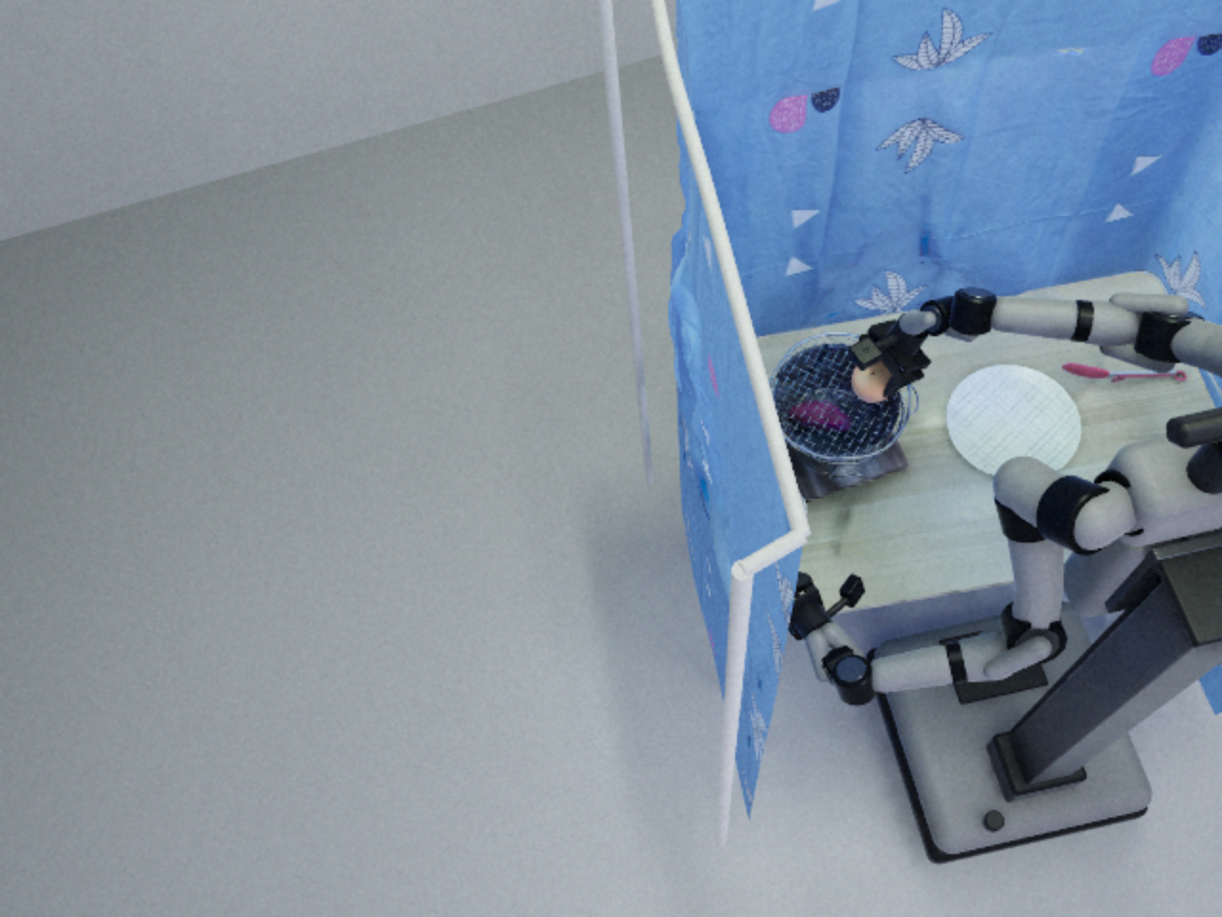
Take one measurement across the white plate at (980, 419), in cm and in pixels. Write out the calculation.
Real span ≈ 25.0 cm
Edge pixels: (947, 420), (1080, 420)
Span in pixels = 1080 - 947 = 133 px
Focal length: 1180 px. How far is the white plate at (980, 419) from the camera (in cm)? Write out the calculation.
Depth = focal length × real span / span in pixels = 1180 × 25.0 / 133 = 221.8 cm
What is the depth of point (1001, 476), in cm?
166.5
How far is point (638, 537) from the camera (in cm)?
302.4
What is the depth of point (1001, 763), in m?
2.436
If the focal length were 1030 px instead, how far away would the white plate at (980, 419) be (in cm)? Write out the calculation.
Depth = focal length × real span / span in pixels = 1030 × 25.0 / 133 = 193.6 cm
